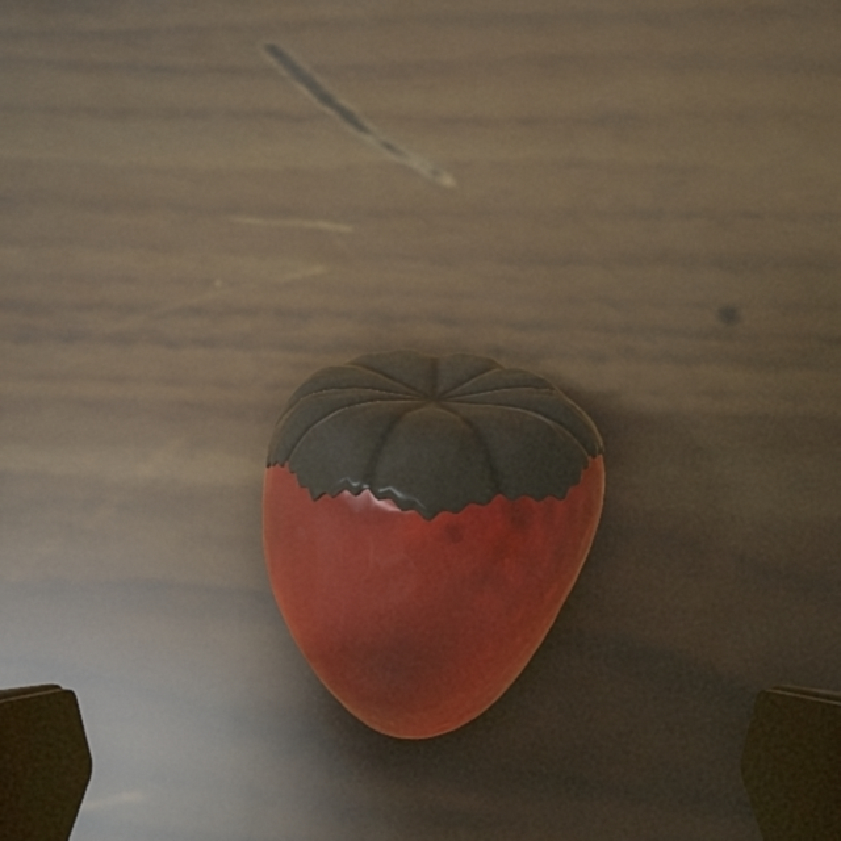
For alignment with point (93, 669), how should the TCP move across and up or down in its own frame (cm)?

The gripper should go 4 centimeters left and 2 centimeters down.

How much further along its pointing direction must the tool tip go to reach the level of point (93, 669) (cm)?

3 centimeters from the fingertips.

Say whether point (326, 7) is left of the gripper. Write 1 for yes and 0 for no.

1

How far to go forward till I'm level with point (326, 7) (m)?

About 0.10 meters.

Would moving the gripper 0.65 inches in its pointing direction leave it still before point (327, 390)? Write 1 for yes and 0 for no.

1

